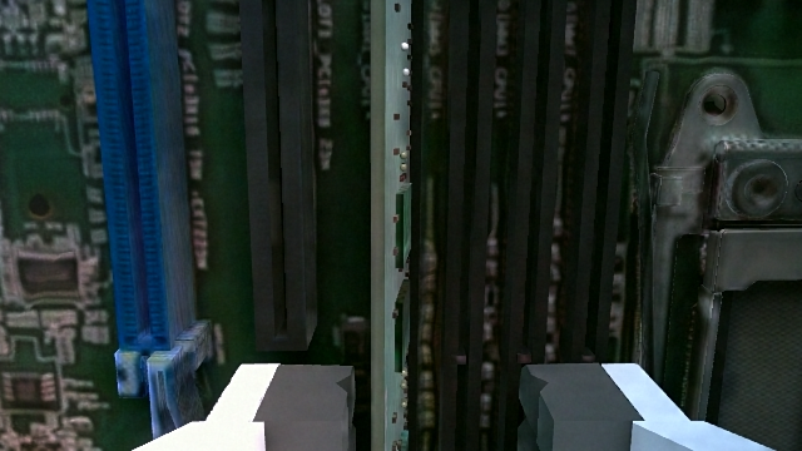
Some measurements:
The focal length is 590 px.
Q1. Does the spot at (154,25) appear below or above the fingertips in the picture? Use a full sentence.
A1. The spot at (154,25) appears above the fingertips in the picture.

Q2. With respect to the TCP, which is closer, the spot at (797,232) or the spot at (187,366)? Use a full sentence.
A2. Between the spot at (797,232) and the spot at (187,366), the closer to the fingers is the spot at (187,366).

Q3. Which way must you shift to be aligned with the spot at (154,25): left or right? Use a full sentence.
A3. In the photo, the spot at (154,25) is found to the left of the gripper.

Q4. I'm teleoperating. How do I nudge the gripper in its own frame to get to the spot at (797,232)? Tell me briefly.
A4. Go 2.1 inches right, 0.9 inches up and 0.4 inches forward.

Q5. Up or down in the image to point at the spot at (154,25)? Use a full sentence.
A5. From the wrist cam's viewpoint, getting the tool on the spot at (154,25) means going up.

